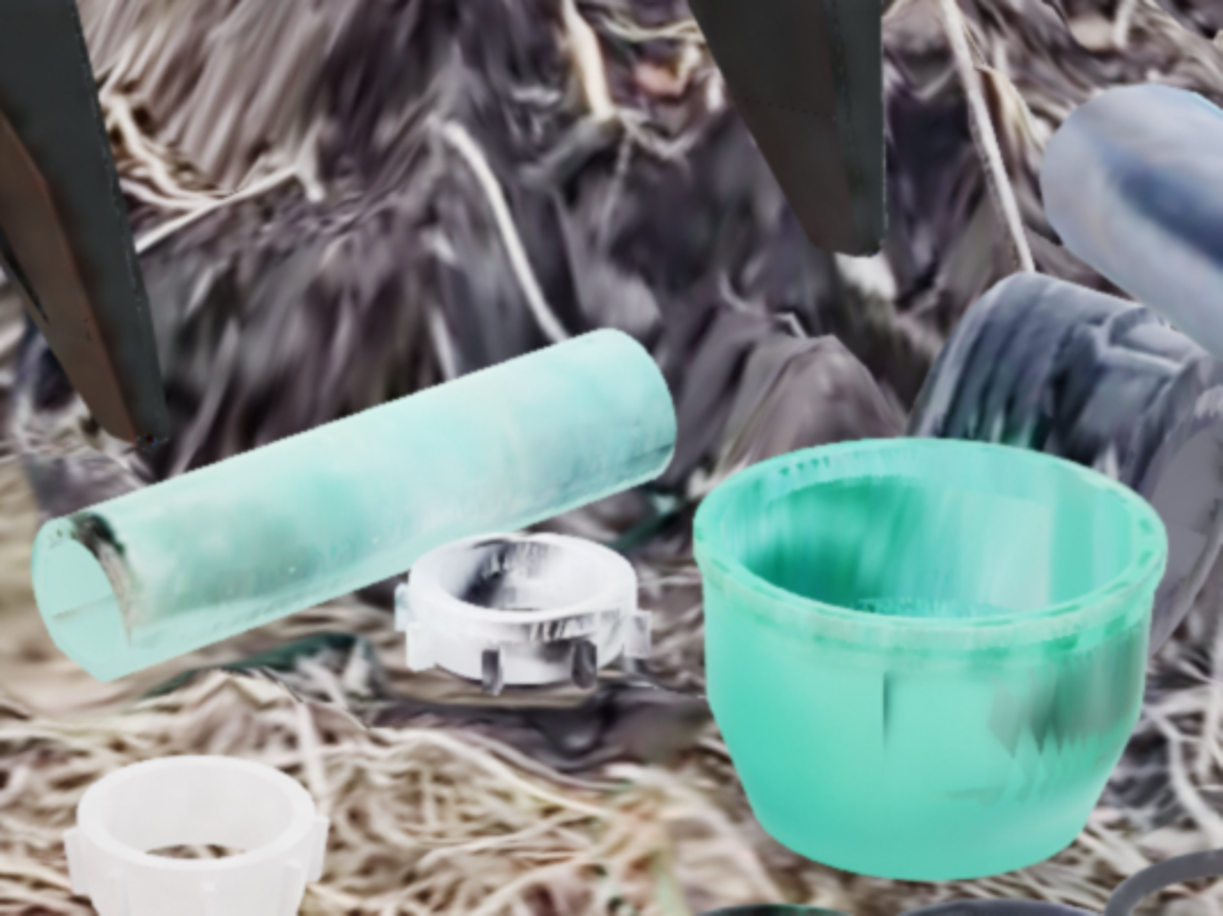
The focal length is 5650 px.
* **breadth of the green nut @ <1006, 676>:** 6.4 centimeters
* **the white grip ring @ <469, 568> distance to camera:** 88.7 centimeters
* **depth of the green nut @ <1006, 676>:** 79.5 centimeters
